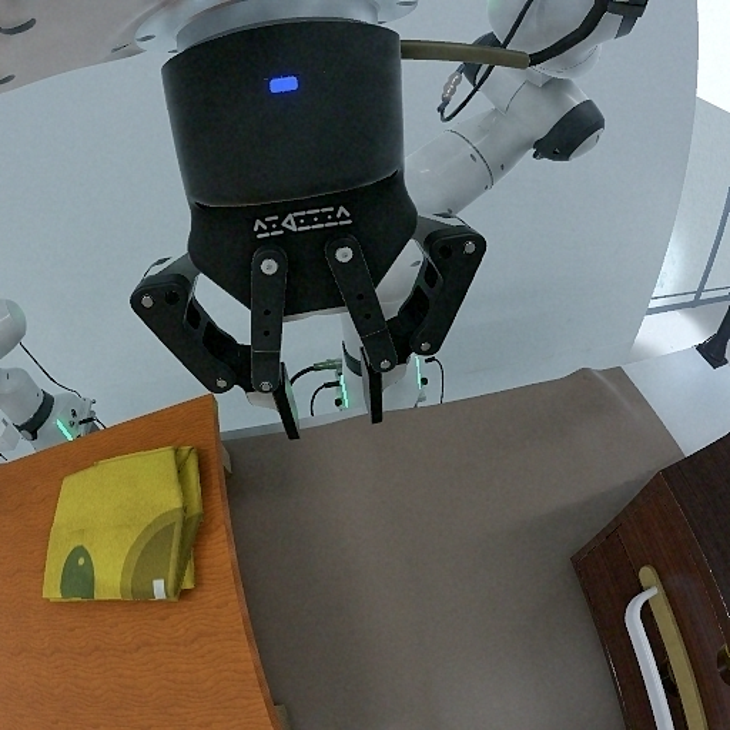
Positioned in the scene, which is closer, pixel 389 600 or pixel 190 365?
pixel 190 365

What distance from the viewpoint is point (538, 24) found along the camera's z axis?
7.09 inches

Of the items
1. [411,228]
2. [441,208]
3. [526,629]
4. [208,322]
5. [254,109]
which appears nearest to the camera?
[254,109]

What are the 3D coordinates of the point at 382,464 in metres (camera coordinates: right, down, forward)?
(0.024, 0.131, 0.469)

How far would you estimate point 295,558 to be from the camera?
1.276 ft

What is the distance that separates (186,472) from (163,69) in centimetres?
37.1

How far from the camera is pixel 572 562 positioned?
334 millimetres

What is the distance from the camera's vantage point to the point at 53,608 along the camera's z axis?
0.229 m

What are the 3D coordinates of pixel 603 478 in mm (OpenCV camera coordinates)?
(325, 154, 406)

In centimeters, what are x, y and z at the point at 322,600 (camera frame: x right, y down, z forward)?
(-4.7, 26.4, 34.7)

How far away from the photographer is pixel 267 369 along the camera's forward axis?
14.8cm

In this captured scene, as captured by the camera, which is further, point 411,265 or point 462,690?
point 411,265

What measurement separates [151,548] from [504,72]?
2.179 feet

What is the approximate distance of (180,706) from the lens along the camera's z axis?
0.179 meters

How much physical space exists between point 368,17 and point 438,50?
0.095ft

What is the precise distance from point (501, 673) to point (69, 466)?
0.587 meters

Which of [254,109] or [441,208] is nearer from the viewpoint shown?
[254,109]

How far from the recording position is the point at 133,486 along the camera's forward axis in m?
0.321

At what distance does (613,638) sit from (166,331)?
0.455 metres

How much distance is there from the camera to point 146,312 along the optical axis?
11.7 cm

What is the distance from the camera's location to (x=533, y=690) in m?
0.238

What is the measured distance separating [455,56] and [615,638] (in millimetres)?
464

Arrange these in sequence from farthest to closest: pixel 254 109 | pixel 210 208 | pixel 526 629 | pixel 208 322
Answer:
pixel 526 629 → pixel 208 322 → pixel 210 208 → pixel 254 109
